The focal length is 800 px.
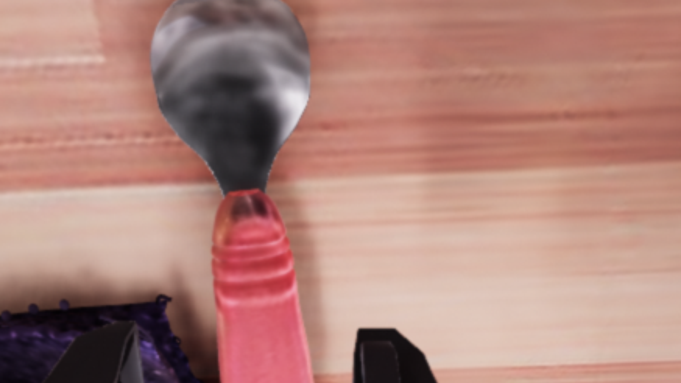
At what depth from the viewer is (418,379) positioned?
0.414ft

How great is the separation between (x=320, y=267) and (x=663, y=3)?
0.091 metres

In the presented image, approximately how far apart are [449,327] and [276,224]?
57 mm

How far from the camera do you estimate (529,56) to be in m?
0.160

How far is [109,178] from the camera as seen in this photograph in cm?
17.2

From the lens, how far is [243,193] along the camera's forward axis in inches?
6.55

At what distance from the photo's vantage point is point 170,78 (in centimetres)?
15.5

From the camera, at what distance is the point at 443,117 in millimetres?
167

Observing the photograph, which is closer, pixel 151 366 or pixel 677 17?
pixel 677 17

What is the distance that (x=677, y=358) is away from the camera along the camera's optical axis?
0.207 metres

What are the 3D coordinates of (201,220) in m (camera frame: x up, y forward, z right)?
(-0.006, 0.178, -0.031)

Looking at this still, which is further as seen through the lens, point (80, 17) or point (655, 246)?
point (655, 246)

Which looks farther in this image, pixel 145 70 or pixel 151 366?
pixel 151 366

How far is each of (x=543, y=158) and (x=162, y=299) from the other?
3.69 inches

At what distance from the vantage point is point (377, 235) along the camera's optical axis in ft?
0.599

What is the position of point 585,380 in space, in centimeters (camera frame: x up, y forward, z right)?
(-4.9, 21.0, 6.3)

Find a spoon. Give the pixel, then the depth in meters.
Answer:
(229, 84), 0.159 meters

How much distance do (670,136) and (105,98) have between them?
0.389 feet
